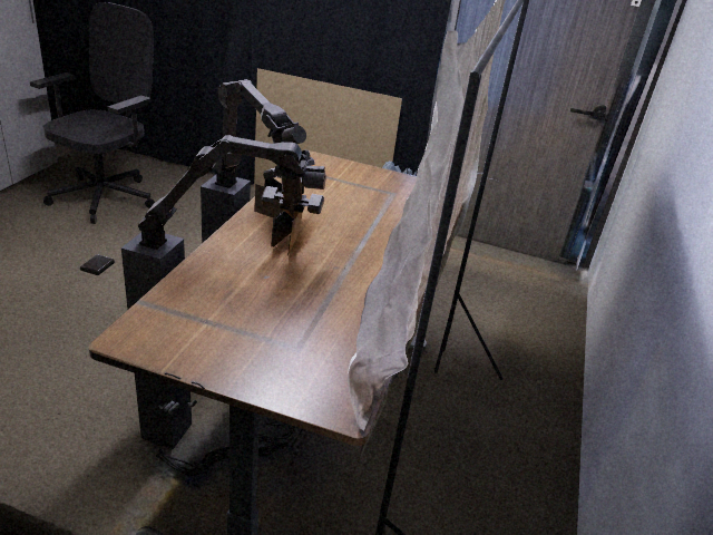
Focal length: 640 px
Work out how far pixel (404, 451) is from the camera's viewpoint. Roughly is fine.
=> 2.6 m
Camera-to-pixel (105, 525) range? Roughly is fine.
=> 2.2 m
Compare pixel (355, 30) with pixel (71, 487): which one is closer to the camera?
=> pixel (71, 487)
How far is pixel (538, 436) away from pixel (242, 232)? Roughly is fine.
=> 1.5 m
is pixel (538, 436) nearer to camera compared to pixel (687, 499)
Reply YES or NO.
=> NO
